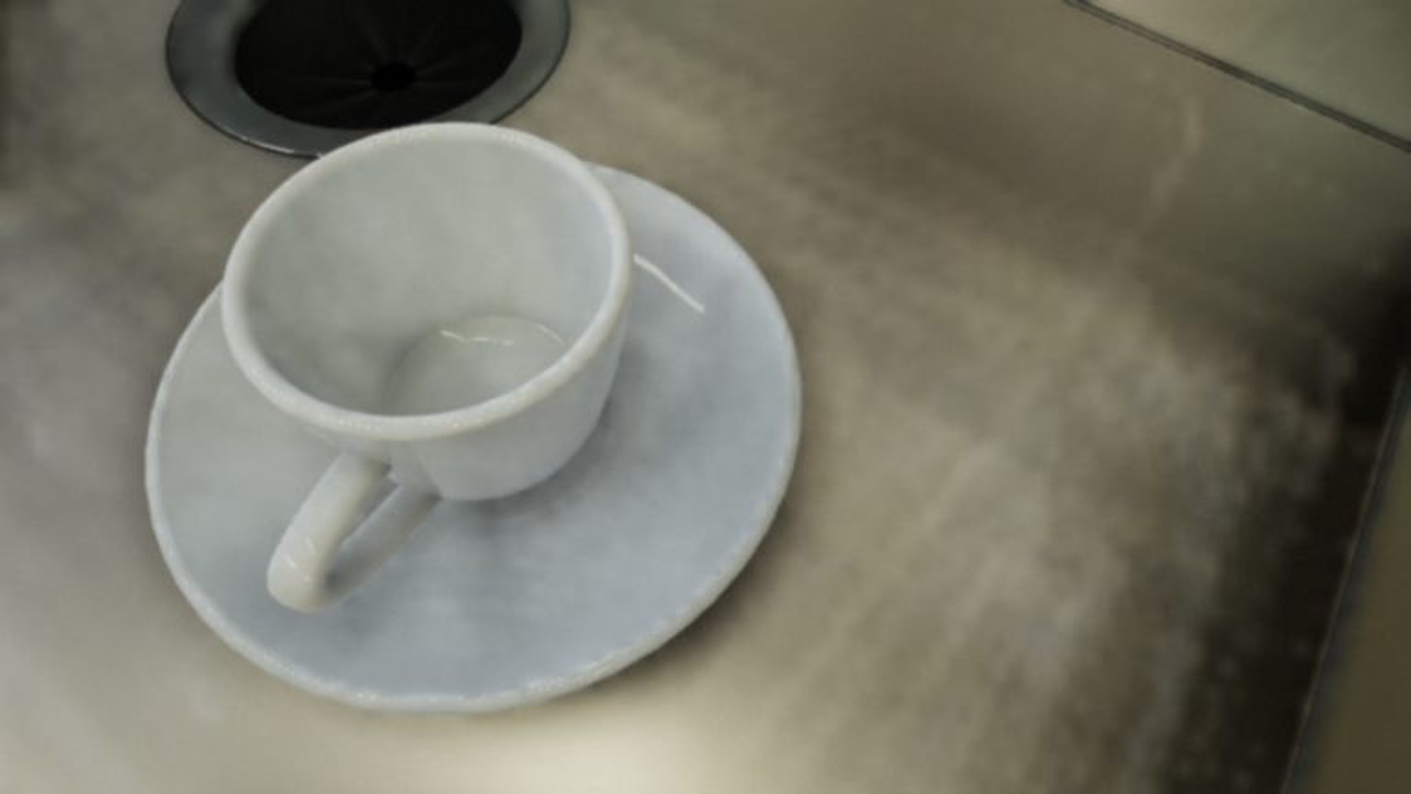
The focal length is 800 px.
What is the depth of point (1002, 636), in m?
0.153
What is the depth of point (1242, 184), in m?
0.217
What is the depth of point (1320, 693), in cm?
14.9
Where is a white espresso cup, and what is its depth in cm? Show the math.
Position in the image: (390, 263)
Edges: (401, 129), (465, 499)
Apparent size = √((465 − 401)² + (499 − 129)²) = 375 px
Actual size ≈ 6.6 cm
Distance from the camera = focal length × actual size ÷ apparent size = 800 × 6.6 ÷ 375 = 14.1 cm
